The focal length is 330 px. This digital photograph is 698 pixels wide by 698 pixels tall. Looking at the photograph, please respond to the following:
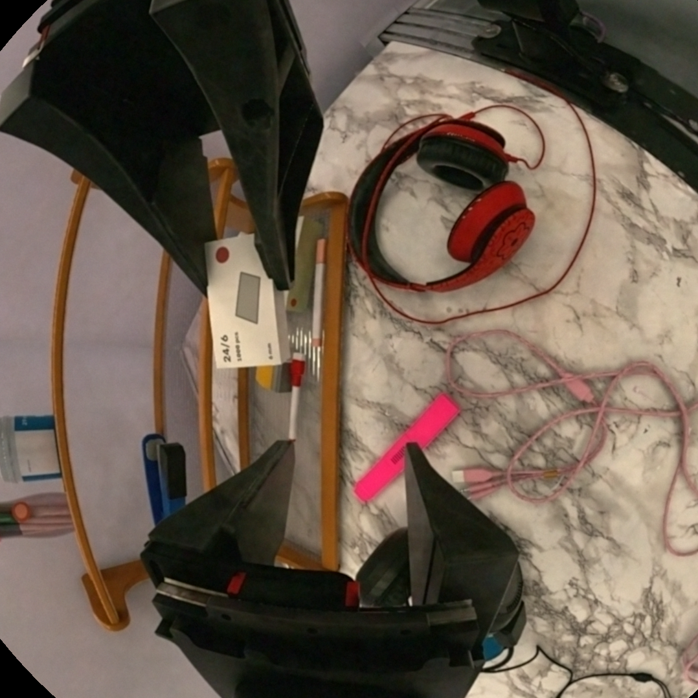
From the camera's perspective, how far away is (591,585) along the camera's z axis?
0.201 metres

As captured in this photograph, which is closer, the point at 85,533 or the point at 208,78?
the point at 208,78

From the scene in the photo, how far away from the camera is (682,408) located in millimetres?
162

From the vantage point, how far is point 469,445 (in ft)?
0.964

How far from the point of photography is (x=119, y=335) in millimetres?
557

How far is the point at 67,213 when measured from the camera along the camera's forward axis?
0.331 metres

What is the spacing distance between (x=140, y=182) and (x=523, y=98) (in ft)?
1.272

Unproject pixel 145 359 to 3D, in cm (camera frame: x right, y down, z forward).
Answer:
(-43.6, 2.4, 60.7)

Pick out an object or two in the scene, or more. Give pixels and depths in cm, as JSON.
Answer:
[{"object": "black headphone cable", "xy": [542, 651], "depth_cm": 21.0}, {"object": "red headphone cable", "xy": [583, 239], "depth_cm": 22.8}, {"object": "pink headphone cable", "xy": [570, 379], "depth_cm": 23.1}]

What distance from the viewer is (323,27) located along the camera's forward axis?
0.332m

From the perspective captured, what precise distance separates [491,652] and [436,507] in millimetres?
323

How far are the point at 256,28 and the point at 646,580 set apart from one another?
0.446 meters

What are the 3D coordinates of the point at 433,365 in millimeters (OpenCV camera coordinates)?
(85, 17, 320)

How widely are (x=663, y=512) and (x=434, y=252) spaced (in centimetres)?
35.4

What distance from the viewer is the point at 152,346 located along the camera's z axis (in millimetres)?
638

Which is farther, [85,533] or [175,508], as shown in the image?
[175,508]

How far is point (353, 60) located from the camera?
1.326 ft

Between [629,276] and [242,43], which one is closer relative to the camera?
[242,43]
